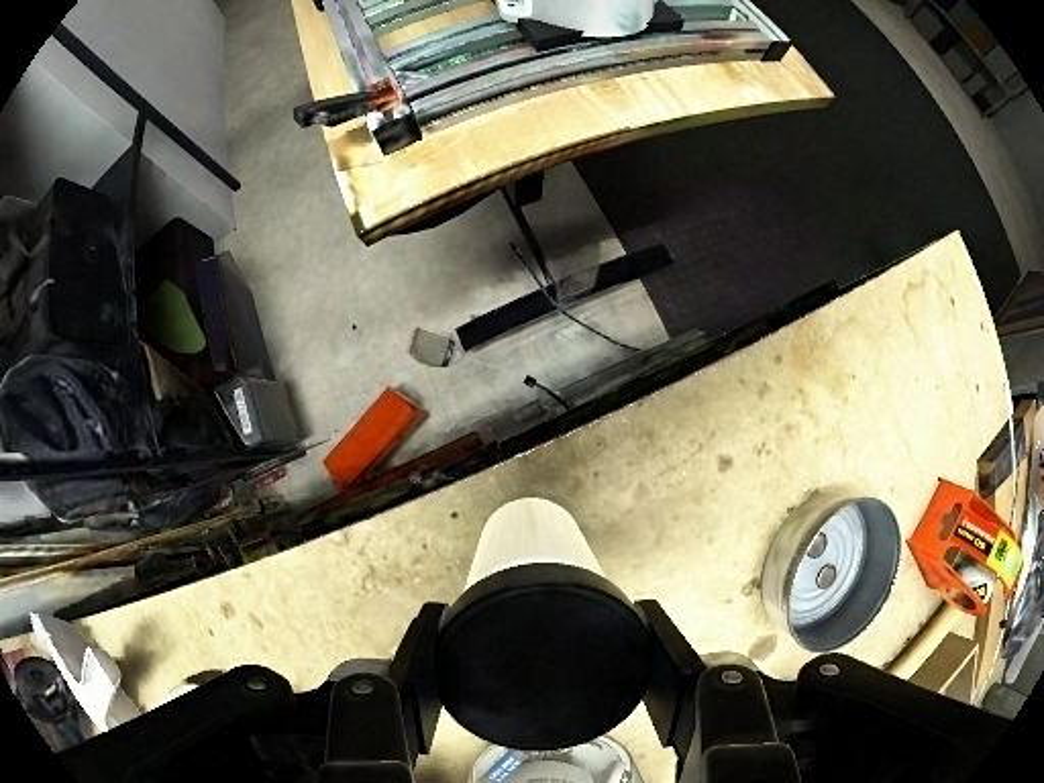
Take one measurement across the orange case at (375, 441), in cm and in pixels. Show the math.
Actual size ≈ 12.0 cm
Edges: (355, 424), (389, 453)
Size in pixels = √((389 - 355)² + (453 - 424)²) = 45 px
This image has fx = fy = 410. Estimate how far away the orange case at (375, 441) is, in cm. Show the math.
Depth = focal length × actual size / size in pixels = 410 × 12.0 / 45 = 109.3 cm
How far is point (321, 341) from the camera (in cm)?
112.5
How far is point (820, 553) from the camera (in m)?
0.172
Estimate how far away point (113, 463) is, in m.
0.409
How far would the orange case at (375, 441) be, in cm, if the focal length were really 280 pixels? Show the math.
Depth = focal length × actual size / size in pixels = 280 × 12.0 / 45 = 74.7 cm
